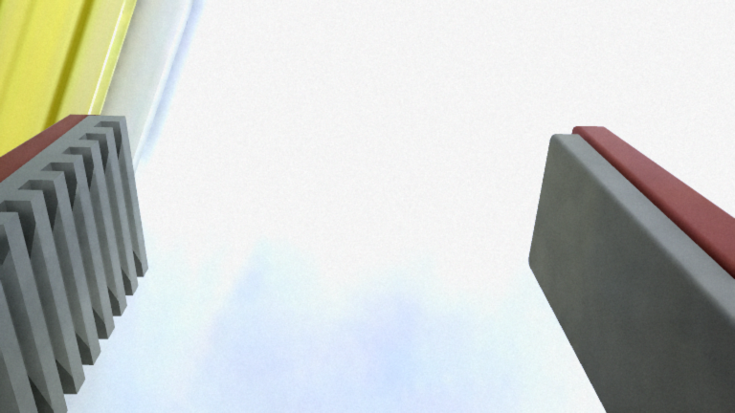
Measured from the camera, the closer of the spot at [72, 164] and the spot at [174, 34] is the spot at [72, 164].
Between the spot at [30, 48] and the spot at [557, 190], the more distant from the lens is the spot at [30, 48].
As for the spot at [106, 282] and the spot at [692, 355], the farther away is the spot at [106, 282].
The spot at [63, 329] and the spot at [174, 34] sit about 6 inches from each other.
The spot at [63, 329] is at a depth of 2 inches.
